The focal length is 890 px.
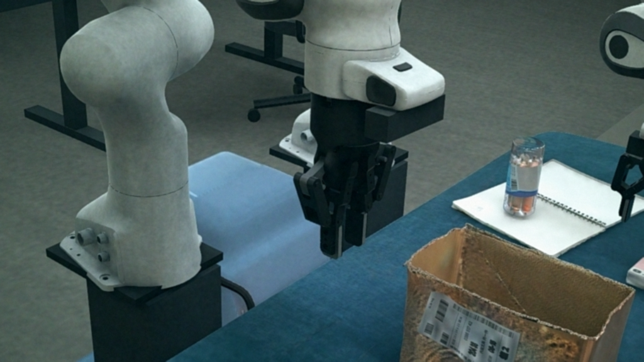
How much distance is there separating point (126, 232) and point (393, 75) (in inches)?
22.73

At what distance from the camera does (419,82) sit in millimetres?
780

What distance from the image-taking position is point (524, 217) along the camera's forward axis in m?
1.48

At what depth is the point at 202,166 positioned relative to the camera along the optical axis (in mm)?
1560

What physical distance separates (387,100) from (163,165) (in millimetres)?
497

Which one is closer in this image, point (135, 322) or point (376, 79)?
point (376, 79)

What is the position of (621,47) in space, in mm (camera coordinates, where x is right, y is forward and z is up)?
(400, 1189, 179)

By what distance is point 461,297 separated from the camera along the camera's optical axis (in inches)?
39.81

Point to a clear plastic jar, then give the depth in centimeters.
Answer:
(517, 204), 145.9 centimeters

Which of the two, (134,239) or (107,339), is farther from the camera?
(107,339)

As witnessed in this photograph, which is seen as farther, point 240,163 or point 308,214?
point 240,163

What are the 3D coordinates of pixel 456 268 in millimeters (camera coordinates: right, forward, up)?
(176, 1162, -115)

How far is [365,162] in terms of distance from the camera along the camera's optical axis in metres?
0.87

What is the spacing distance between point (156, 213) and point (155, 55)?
0.760 feet

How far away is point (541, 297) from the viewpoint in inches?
43.47

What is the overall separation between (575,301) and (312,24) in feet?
1.66

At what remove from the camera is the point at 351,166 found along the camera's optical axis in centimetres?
84.7

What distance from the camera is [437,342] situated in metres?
1.06
